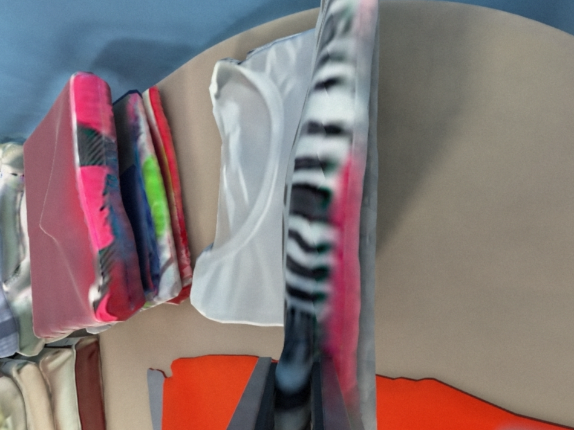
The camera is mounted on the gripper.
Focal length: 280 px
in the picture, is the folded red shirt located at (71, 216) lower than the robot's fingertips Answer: no
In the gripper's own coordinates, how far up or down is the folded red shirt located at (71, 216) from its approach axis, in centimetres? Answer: up by 5.1
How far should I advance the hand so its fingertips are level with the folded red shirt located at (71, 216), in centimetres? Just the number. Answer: 18.5
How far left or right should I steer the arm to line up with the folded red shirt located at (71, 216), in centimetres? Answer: left by 22.8
